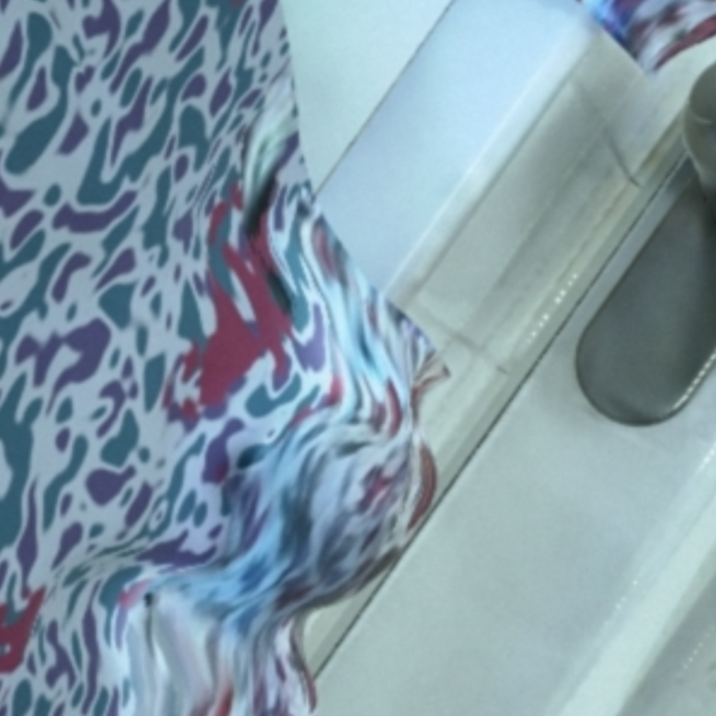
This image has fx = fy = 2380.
<question>Verify: point (637, 150) has smaller depth from the camera than point (493, 131). Reply YES or NO.</question>
<answer>NO</answer>
<question>camera to point (459, 666) distance pls</question>
<answer>Roughly 113.2 centimeters from the viewpoint.</answer>
<question>How far back from the lens is point (712, 562)?</question>
<answer>125.0 centimeters from the camera.</answer>
<question>How far is point (459, 666) away from point (712, 562)?</question>
<answer>roughly 18.6 centimeters</answer>
<question>What's the camera's distance to point (550, 317)?</question>
<answer>It's roughly 114.4 centimeters from the lens.</answer>
<question>How far would I have to move to get from point (606, 362) to point (493, 131) in a straight line?</question>
<answer>My estimate is 36.1 centimeters.</answer>
<question>At what distance from the camera does point (606, 362) appear?</question>
<answer>112.5 centimeters.</answer>
<question>What's the camera depth reading for point (664, 73)?</question>
<answer>Approximately 106.6 centimeters.</answer>
